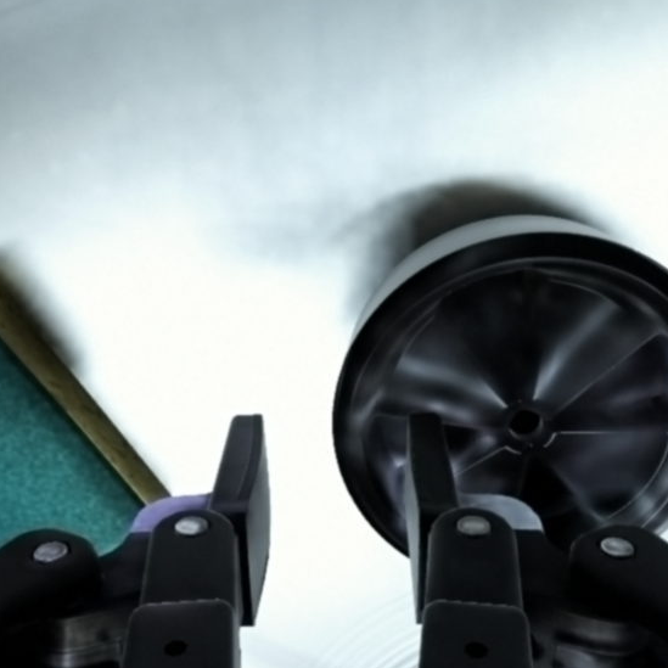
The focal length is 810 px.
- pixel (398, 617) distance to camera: 0.232 m
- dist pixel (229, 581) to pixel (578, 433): 0.101 m
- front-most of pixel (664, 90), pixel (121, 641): pixel (121, 641)
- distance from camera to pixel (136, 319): 0.204 m
